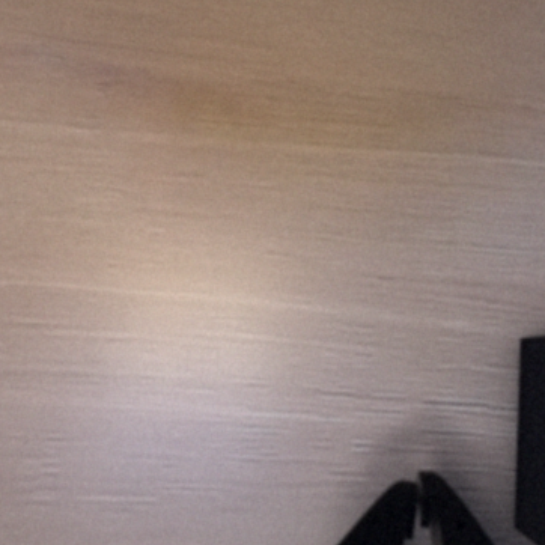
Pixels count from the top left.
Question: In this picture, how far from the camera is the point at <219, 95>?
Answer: About 17.6 cm.

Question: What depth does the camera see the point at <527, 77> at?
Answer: The point at <527, 77> sits about 17.2 cm away.

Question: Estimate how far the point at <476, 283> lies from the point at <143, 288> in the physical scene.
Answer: roughly 12.2 cm

